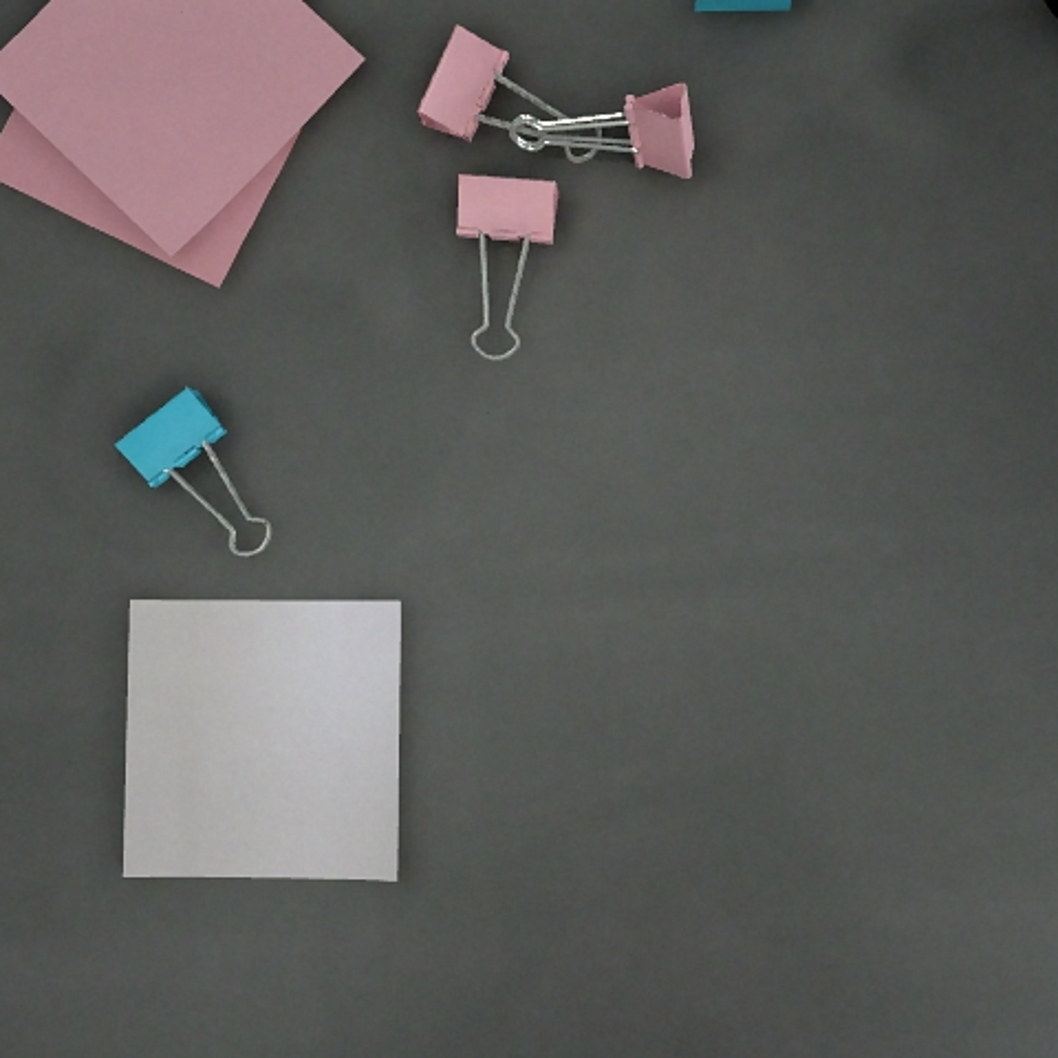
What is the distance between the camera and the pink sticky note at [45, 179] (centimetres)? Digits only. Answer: 39.0
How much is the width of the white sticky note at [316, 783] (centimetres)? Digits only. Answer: 7.2
